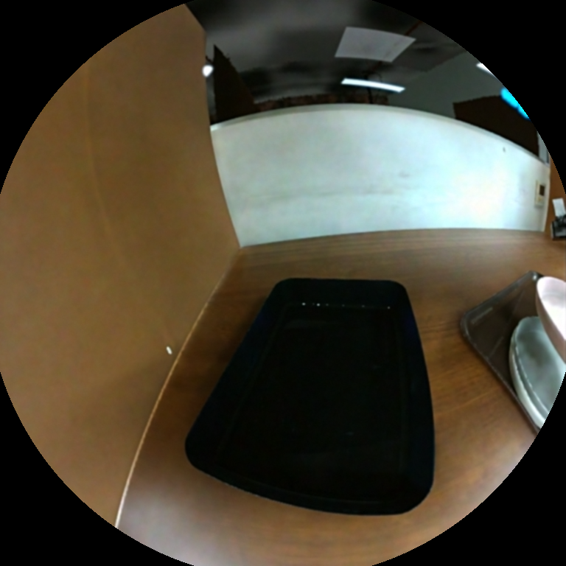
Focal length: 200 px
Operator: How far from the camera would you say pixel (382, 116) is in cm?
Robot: 37.3 centimetres
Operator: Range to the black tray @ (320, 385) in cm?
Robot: 19.2 centimetres
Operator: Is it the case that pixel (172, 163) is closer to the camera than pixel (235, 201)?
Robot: Yes
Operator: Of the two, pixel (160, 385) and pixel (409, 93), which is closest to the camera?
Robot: Pixel (160, 385)
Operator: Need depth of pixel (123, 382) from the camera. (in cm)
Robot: 15.2 centimetres
